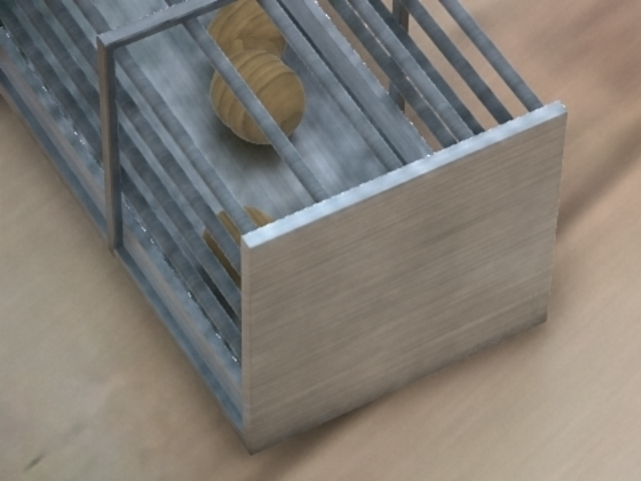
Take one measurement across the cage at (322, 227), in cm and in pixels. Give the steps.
True span: about 8.2 cm
Edges: (93, 227), (556, 227)
Span in the image = 556 - 93 = 463 px
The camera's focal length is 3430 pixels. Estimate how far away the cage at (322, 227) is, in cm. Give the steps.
Distance from the camera = focal length * true span / span in the image = 3430 * 8.2 / 463 = 60.7 cm
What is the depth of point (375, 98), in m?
0.605
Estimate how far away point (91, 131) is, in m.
0.584
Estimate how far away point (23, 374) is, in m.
0.576
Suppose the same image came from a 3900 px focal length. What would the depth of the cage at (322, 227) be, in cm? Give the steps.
Distance from the camera = focal length * true span / span in the image = 3900 * 8.2 / 463 = 69.1 cm
